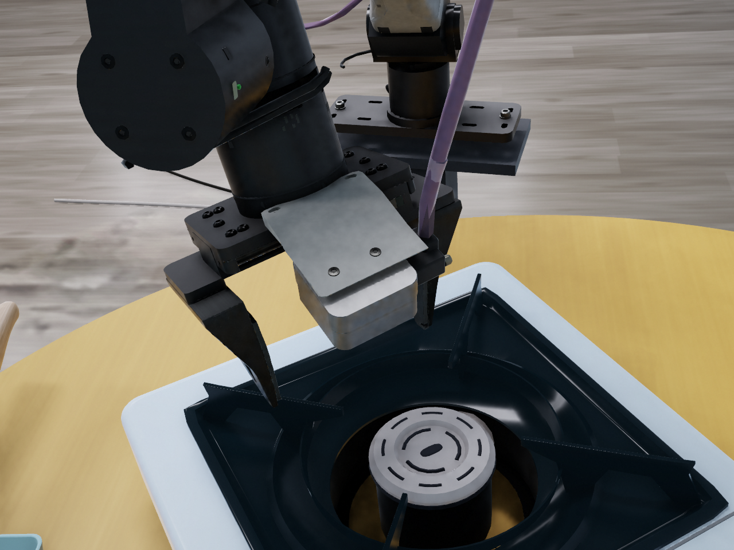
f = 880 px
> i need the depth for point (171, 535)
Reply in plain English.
The camera sees point (171, 535) at a depth of 45.1 cm.
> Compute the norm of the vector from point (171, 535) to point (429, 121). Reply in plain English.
The actual distance between point (171, 535) and point (429, 121) is close to 54.2 cm.
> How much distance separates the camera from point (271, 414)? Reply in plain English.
From the viewpoint of this photo, point (271, 414) is 49.3 cm away.
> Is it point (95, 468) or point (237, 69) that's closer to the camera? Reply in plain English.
In the comparison between point (95, 468) and point (237, 69), the closer to the camera is point (237, 69).
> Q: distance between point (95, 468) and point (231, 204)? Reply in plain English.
The real-world distance between point (95, 468) and point (231, 204) is approximately 25.5 cm.
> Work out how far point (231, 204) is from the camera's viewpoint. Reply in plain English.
The photo places point (231, 204) at a depth of 44.2 cm.
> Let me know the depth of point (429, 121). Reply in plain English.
Point (429, 121) lies at roughly 88.1 cm from the camera.
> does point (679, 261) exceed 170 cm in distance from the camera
no
